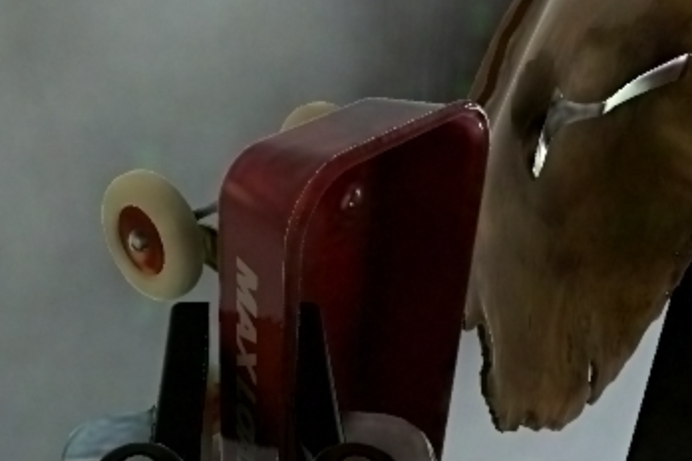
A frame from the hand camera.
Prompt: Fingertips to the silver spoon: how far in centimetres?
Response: around 17.9 centimeters

